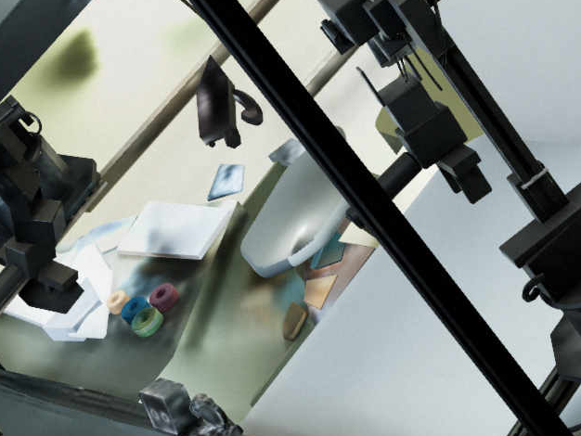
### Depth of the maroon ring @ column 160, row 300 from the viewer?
10.1 feet

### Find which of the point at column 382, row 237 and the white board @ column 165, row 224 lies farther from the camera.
The white board @ column 165, row 224

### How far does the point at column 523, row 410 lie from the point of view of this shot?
6.3 feet

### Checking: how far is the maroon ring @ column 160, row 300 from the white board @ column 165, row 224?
0.5 feet

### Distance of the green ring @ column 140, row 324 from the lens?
10.0 feet

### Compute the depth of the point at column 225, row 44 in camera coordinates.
5.7 feet

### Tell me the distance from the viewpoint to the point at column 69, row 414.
8.6 feet

